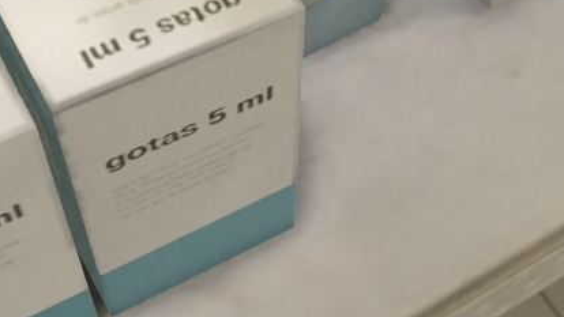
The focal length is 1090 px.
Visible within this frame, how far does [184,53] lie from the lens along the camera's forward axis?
0.20m

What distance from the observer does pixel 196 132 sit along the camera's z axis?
220 millimetres

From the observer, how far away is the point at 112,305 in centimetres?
26.4

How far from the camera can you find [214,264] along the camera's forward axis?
0.28m

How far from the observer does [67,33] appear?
0.20 m

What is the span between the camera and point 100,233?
9.19 inches

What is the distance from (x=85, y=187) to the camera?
21.6 cm

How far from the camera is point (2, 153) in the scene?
19.1 centimetres

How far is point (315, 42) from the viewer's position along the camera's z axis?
12.03 inches
